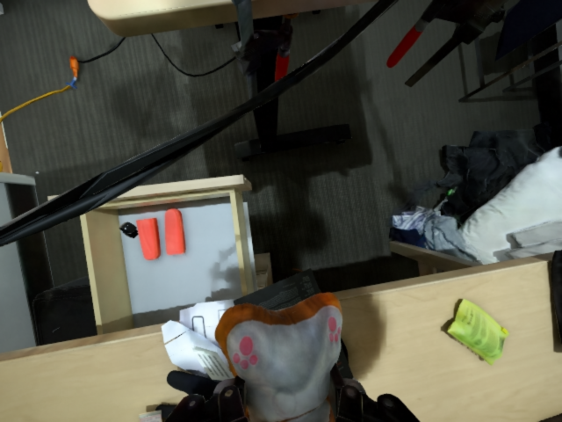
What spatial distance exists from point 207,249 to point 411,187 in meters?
1.164

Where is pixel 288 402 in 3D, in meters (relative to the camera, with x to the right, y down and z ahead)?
(0.004, 0.115, 0.106)

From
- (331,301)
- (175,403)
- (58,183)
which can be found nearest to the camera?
(331,301)

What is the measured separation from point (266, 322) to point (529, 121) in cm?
193.9

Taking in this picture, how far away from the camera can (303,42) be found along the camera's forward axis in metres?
1.021

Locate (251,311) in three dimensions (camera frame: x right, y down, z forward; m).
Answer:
(-0.021, 0.072, 0.126)

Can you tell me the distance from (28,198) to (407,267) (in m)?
2.140

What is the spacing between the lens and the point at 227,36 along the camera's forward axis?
1.000 meters

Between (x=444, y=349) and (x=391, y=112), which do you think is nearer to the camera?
(x=444, y=349)

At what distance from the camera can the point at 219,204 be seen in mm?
470

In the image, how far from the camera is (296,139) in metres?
0.943

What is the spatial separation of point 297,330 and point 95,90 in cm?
152.8

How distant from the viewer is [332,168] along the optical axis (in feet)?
3.419

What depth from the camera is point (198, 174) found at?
100.6 cm

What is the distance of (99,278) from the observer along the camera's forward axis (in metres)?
0.394

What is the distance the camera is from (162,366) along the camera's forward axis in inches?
10.41

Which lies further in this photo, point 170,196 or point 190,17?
point 170,196
